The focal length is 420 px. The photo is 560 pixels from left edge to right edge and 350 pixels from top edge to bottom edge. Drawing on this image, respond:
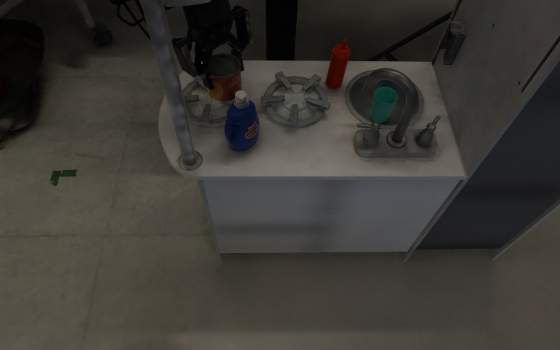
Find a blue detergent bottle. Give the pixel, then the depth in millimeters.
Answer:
(239, 122), 725 millimeters

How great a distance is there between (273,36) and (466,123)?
599 millimetres

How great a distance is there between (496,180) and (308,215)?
0.379m

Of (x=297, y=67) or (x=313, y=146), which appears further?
(x=297, y=67)

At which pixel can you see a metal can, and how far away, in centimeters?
(230,84), 73.6 centimeters

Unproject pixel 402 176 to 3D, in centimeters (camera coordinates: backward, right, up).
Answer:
(-77.9, 22.7, -0.3)

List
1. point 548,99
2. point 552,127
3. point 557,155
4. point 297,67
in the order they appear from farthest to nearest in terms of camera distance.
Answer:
point 297,67 → point 557,155 → point 552,127 → point 548,99

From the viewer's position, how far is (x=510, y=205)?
915mm

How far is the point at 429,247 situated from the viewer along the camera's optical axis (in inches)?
43.54

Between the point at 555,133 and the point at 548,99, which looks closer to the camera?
the point at 548,99

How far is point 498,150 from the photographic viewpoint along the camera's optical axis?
735mm

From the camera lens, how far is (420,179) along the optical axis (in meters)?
0.790

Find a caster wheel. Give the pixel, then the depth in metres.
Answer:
(98, 31), 1.524 metres

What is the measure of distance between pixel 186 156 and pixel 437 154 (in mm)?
471

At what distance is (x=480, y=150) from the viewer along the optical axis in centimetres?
73.4

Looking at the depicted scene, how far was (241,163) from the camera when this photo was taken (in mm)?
783

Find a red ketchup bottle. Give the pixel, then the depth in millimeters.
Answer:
(336, 71), 848 millimeters

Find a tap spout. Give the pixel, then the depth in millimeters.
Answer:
[409, 93], 692 millimeters

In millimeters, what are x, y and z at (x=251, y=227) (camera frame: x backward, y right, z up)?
(-969, -66, -121)

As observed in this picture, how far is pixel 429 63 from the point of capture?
94.1 cm

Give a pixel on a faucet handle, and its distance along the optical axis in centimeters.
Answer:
[429, 133], 77.0 centimeters

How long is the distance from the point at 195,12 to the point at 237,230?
51.2 centimetres

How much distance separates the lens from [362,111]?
932 millimetres
